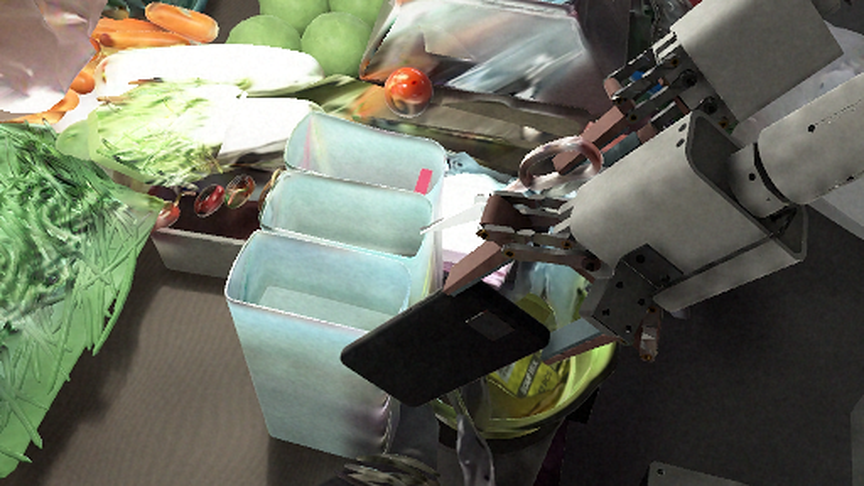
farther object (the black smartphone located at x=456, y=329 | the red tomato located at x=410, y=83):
The red tomato.
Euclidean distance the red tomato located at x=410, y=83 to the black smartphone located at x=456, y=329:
57.3 cm.
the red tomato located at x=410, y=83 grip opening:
6.0 cm.
